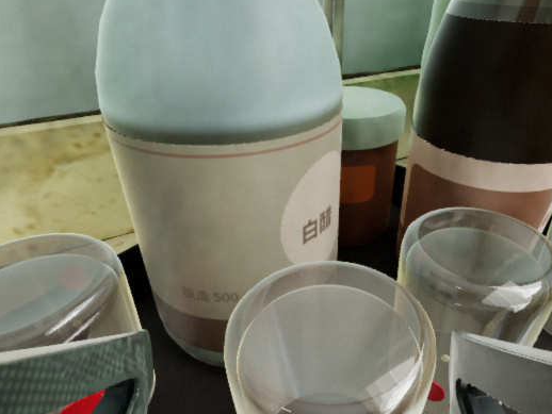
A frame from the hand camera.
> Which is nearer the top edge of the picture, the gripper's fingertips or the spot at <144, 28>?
The spot at <144, 28> is closer to the top edge than the gripper's fingertips.
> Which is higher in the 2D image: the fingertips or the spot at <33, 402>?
The fingertips are higher in the 2D image.
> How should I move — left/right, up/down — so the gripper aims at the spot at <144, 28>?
Correction is 4.1cm left and 8.0cm up.
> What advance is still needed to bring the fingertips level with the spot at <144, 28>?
I'd say 2.6cm.
